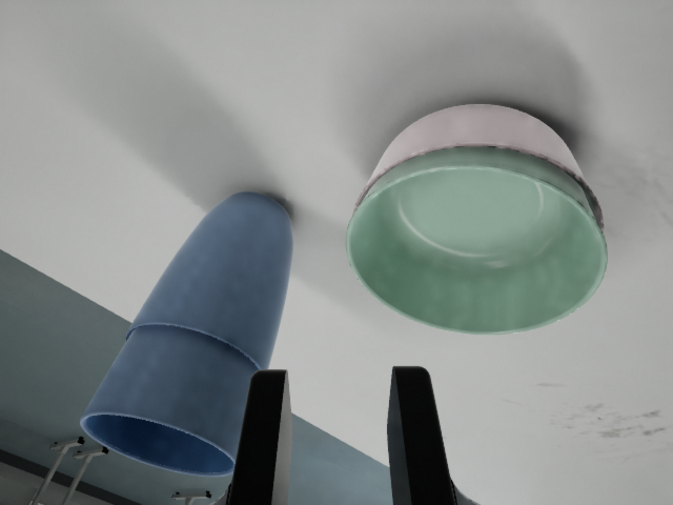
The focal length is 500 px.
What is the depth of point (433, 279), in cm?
28.6
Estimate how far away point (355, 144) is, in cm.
27.0
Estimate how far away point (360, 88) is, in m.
0.244
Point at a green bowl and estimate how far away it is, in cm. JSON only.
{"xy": [450, 215], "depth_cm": 26.7}
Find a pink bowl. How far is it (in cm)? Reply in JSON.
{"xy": [421, 136], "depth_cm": 22.0}
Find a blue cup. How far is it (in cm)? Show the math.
Pixel: (247, 283)
Edge pixels: (170, 262), (288, 287)
Size in pixels = sqrt((288 - 170)^2 + (287 - 262)^2) = 121 px
True size ≈ 6.6 cm
Depth = focal length * true size / size in pixels = 500 * 6.6 / 121 = 27.3 cm
